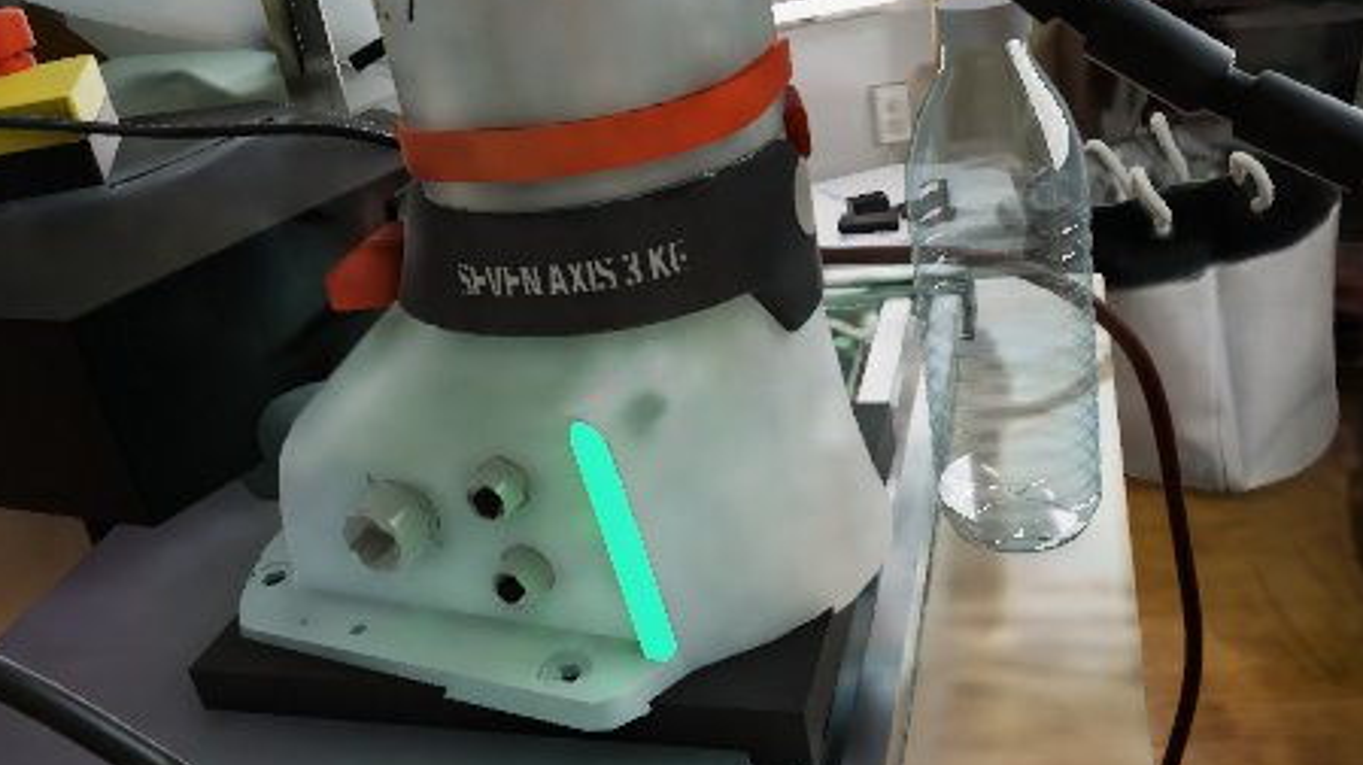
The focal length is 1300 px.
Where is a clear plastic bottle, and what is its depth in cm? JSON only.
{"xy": [975, 253], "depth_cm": 42.3}
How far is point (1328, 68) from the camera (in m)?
1.86
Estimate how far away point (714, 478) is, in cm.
36.6
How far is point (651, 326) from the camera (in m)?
0.35
